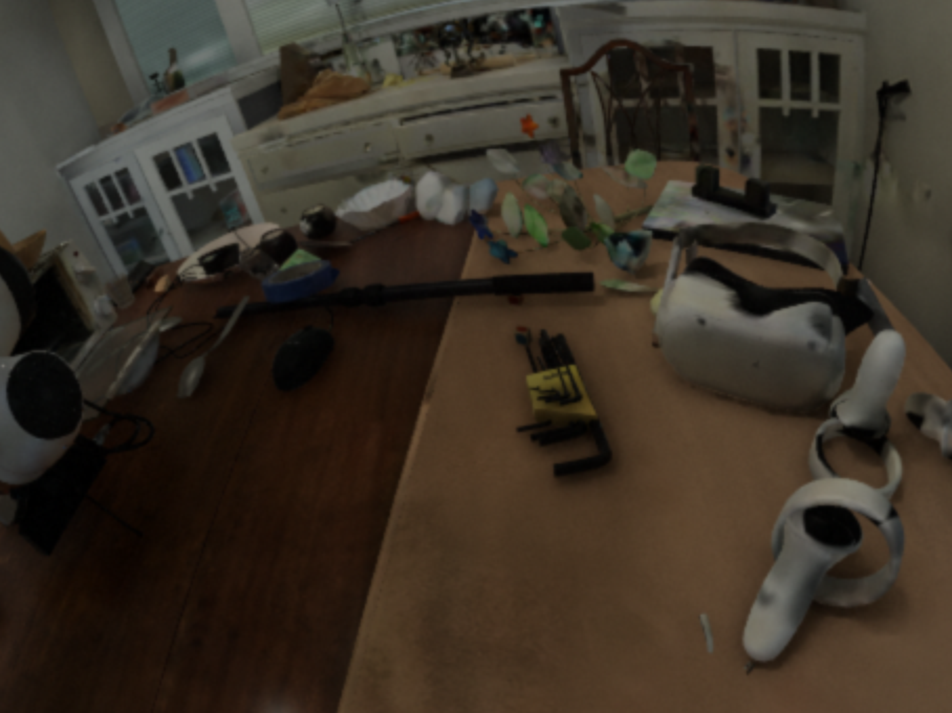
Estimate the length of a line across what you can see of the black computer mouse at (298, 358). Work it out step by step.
Physical size ≈ 9.2 cm
Endpoints: (274, 383), (327, 331)
Size in the image = √((327 − 274)² + (383 − 331)²) = 74 px
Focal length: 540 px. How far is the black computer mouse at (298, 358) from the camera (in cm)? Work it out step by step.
Depth = focal length × physical size / size in the image = 540 × 9.2 / 74 = 67.1 cm
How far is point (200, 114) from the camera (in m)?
1.913
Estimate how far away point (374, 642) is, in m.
0.359
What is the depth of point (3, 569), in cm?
50.8
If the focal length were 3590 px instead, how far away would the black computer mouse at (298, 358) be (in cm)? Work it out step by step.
Depth = focal length × physical size / size in the image = 3590 × 9.2 / 74 = 446.3 cm
